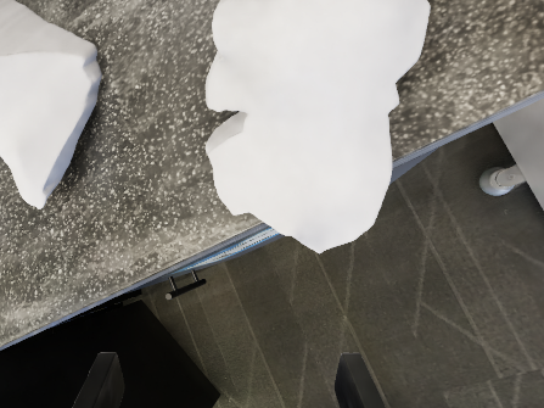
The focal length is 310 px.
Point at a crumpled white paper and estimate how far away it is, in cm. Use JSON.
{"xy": [315, 78], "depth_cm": 11.1}
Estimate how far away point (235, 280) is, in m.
1.101
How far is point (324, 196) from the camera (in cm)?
13.8
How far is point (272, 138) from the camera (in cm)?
14.0
